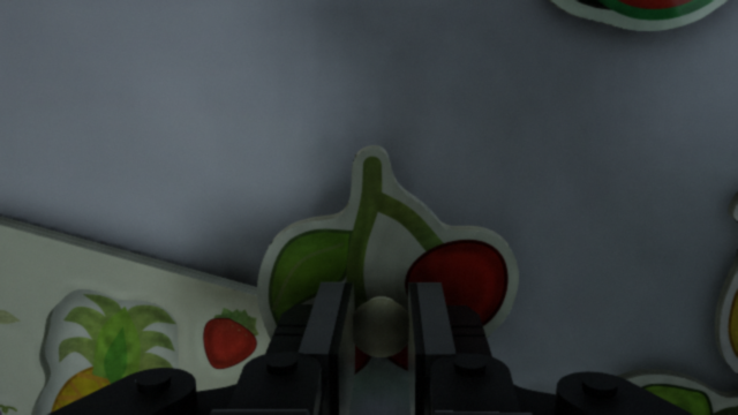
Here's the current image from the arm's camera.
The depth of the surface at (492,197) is 8.1 inches.
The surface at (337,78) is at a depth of 7.8 inches.
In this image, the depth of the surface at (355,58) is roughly 7.8 inches.
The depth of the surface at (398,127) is 7.9 inches.
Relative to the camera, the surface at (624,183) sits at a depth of 8.0 inches.
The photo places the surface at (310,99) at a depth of 7.9 inches.
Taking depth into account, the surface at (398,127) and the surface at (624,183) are 2.5 inches apart.
